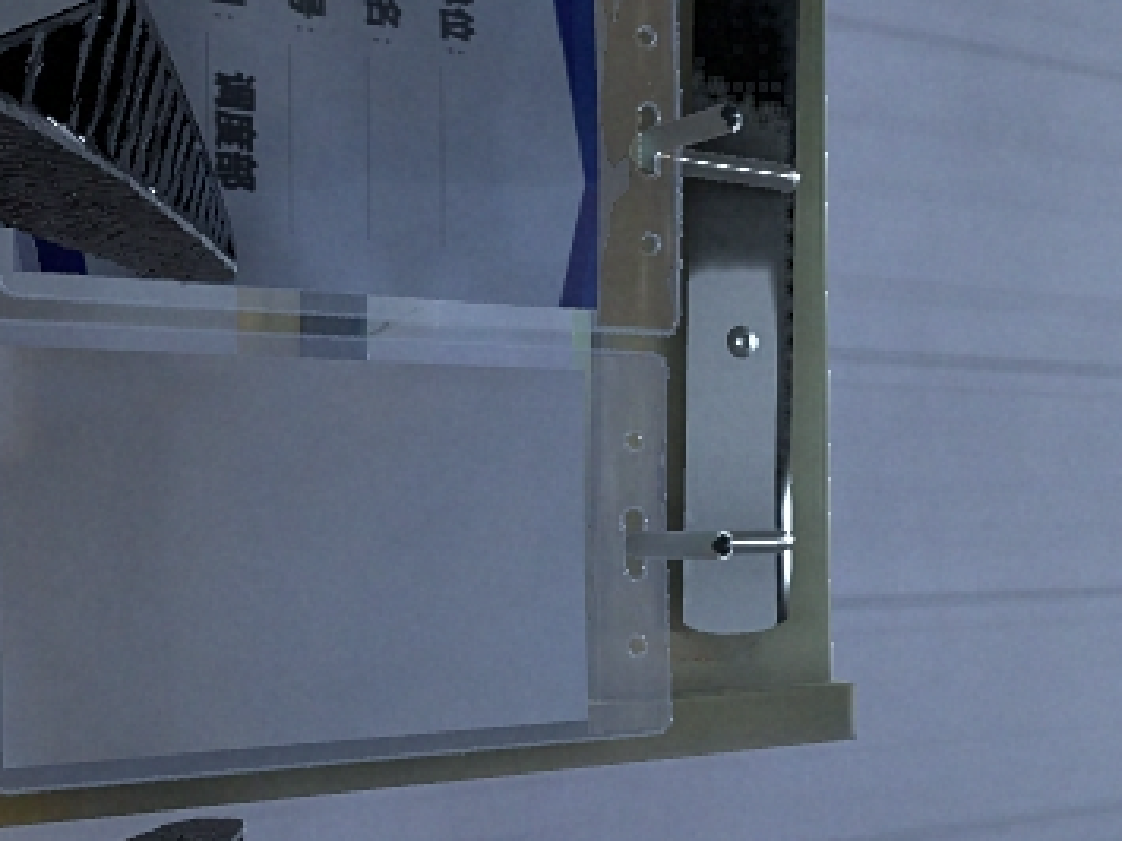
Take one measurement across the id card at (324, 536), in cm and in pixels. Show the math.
Real span ~ 7.5 cm
Edge pixels: (321, 335), (329, 764)
Apparent span = sqrt((329 - 321)**2 + (764 - 335)**2) = 429 px
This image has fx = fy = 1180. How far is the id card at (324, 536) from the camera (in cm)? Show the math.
Depth = focal length * real span / apparent span = 1180 * 7.5 / 429 = 20.6 cm
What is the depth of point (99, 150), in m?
0.136
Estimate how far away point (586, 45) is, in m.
0.222
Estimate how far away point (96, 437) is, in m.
0.191
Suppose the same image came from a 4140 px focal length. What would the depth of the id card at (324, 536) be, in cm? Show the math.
Depth = focal length * real span / apparent span = 4140 * 7.5 / 429 = 72.4 cm
